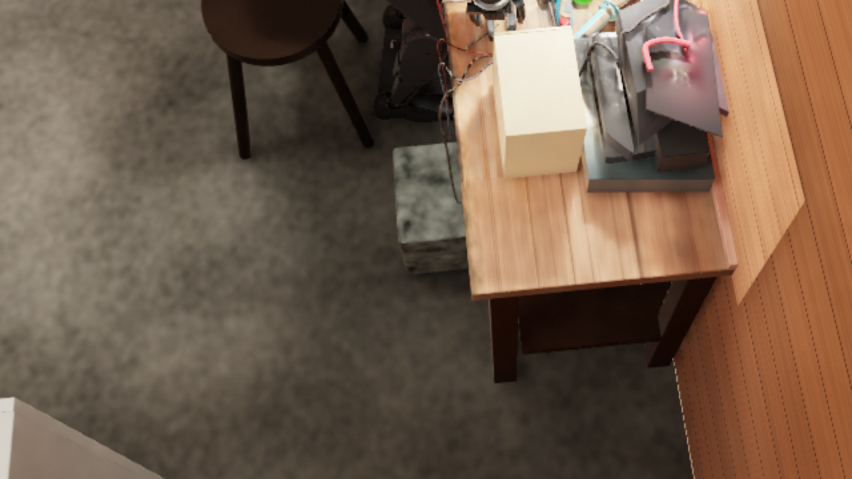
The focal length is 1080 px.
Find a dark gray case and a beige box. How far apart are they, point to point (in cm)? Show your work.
Dark gray case: pixel (676, 76), depth: about 170.4 cm
Beige box: pixel (553, 139), depth: about 170.0 cm
Difference in the image plane: about 21.9 cm
Depth difference = 170.4 - 170.0 = 0.4 cm
Straight-line distance = sqrt(difference in the image plane^2 + depth difference^2) = sqrt(21.9^2 + 0.4^2) = 21.9 cm
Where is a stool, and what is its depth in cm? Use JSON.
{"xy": [280, 3], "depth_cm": 230.1}
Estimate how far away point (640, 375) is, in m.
2.381
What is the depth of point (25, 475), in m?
1.492
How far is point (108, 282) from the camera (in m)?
2.502
